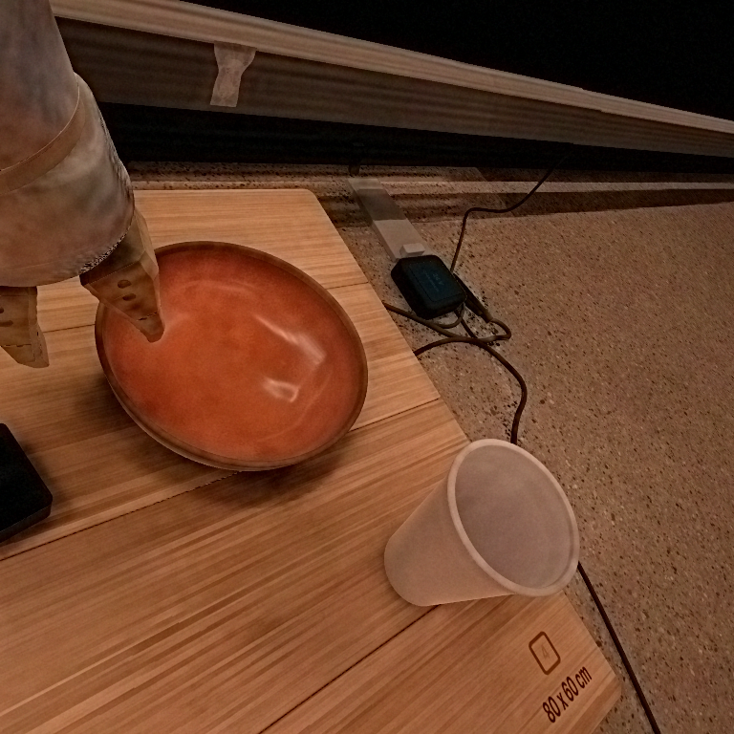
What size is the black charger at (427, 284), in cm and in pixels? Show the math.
Physical size ≈ 21.4 cm
Edge pixels: (400, 248), (448, 313)
Apparent size = √((448 - 400)² + (313 - 248)²) = 81 px
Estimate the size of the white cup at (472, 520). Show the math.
Physical size ≈ 12.2 cm
Edge pixels: (400, 526), (574, 513)
Apparent size = √((574 - 400)² + (526 - 513)²) = 174 px
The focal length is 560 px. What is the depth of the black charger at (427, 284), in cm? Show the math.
Distance = focal length · physical size / apparent size = 560 · 21.4 / 81 = 148.0 cm
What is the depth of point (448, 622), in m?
0.432
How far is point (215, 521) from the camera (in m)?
0.392
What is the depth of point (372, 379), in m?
0.536
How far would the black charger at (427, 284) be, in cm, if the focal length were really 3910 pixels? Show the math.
Distance = focal length · physical size / apparent size = 3910 · 21.4 / 81 = 1033.0 cm
